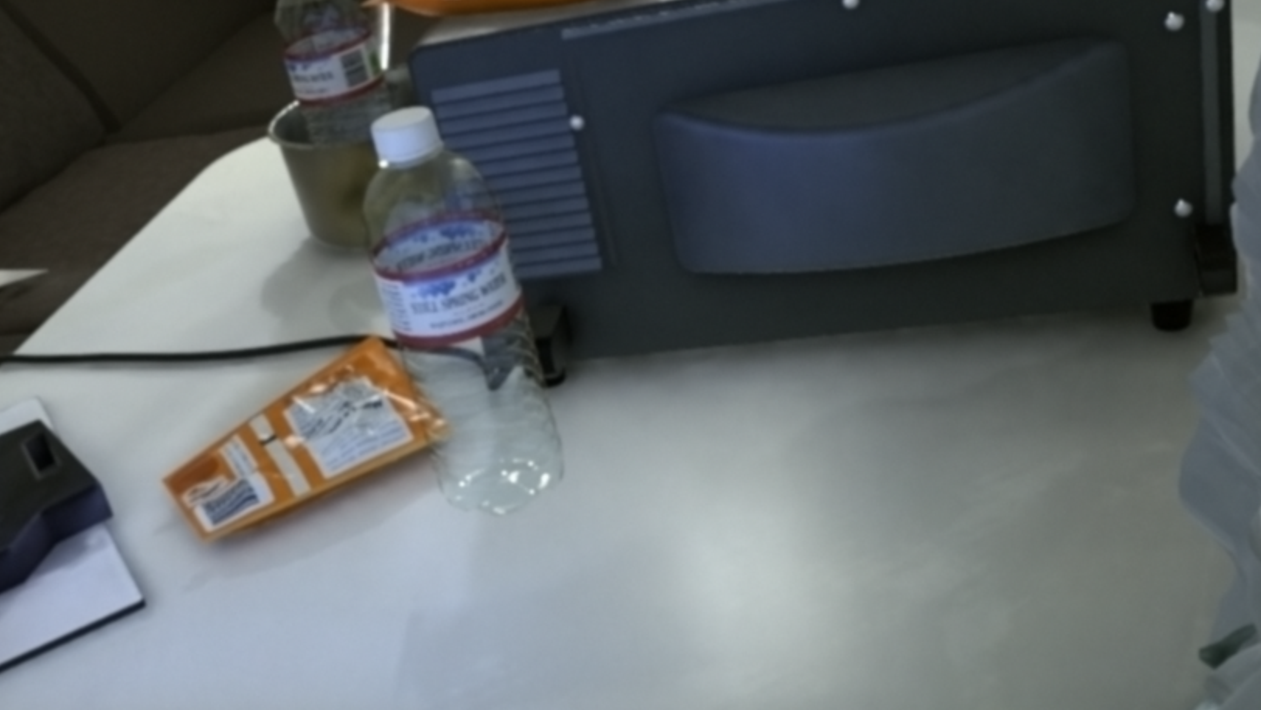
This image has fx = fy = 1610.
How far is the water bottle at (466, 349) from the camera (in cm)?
77.2
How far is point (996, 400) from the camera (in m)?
0.754
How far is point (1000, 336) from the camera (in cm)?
80.2
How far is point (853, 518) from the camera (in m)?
0.702
